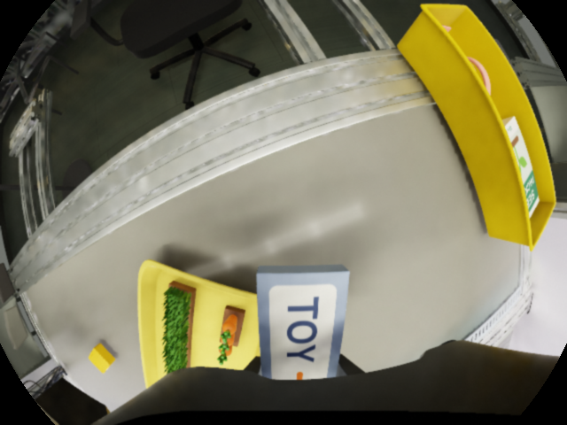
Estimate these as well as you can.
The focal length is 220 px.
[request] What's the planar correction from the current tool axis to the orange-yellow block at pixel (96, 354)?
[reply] left 32.1 centimetres; down 15.5 centimetres
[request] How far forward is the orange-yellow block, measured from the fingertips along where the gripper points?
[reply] 9.1 centimetres
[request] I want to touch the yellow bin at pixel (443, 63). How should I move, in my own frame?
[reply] right 17.0 centimetres; up 25.1 centimetres; forward 5.7 centimetres
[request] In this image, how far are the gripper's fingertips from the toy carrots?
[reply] 9.3 centimetres
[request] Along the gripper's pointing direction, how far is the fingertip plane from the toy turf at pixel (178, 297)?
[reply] 8.6 centimetres
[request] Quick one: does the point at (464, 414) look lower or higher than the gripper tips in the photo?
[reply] lower
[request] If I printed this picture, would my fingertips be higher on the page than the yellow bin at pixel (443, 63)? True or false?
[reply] false
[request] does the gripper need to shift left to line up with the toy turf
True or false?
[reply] true
